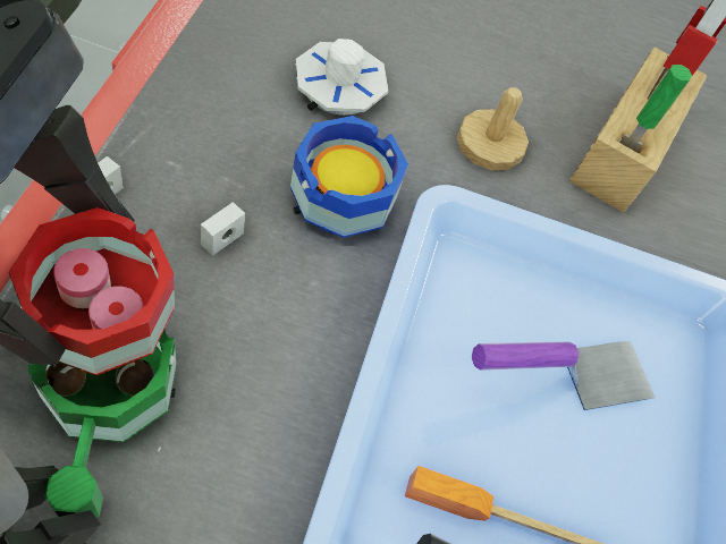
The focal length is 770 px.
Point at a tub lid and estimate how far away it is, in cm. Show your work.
Location: (359, 75)
Edges: (334, 40), (347, 114)
Size in the image = √((347 − 334)² + (114 − 40)²) = 75 px
True size ≈ 5.9 cm
Distance = focal length × true size ÷ size in the image = 770 × 5.9 ÷ 75 = 60.6 cm
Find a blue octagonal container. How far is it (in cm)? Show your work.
Location: (363, 211)
Edges: (319, 227), (372, 123)
Size in the image = √((372 − 319)² + (227 − 123)²) = 117 px
True size ≈ 8.7 cm
Distance = focal length × true size ÷ size in the image = 770 × 8.7 ÷ 117 = 57.3 cm
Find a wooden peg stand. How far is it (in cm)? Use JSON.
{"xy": [496, 141], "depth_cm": 64.2}
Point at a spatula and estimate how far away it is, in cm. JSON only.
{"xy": [599, 384], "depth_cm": 54.8}
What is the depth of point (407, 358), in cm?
53.5
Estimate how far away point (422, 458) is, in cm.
50.0
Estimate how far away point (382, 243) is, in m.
0.585
